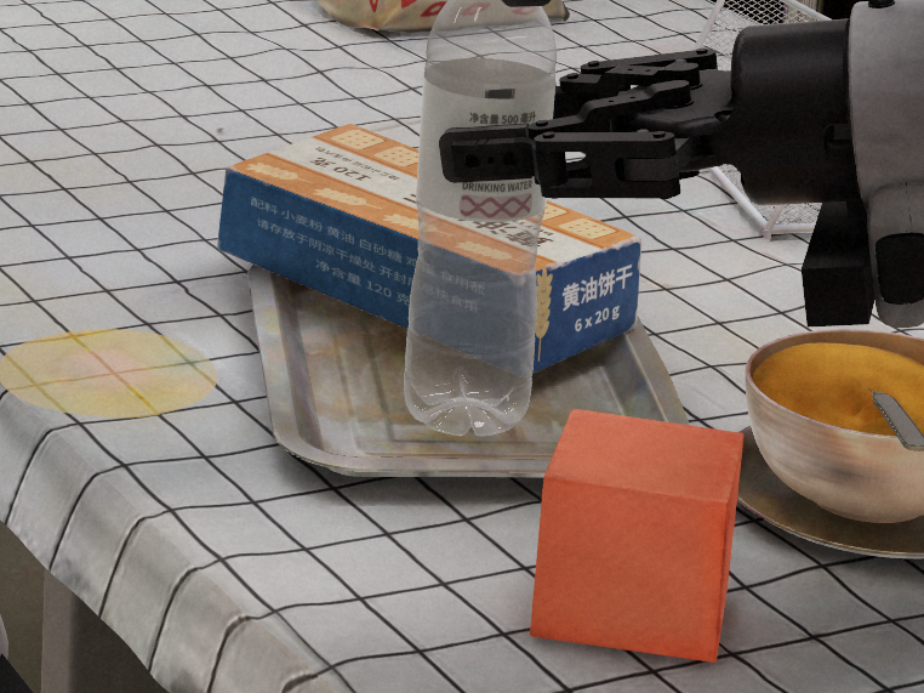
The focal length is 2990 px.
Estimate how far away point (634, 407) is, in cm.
134.8
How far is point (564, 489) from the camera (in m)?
1.13
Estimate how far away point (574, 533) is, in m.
1.13
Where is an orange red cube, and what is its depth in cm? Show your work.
Pixel: (606, 527)
Endpoints: (619, 649), (651, 420)
Apparent span = sqrt((651 - 619)^2 + (649 - 420)^2) = 231 px
Actual span ≈ 9.2 cm
Distance = focal length * actual span / apparent span = 2990 * 9.2 / 231 = 119.1 cm
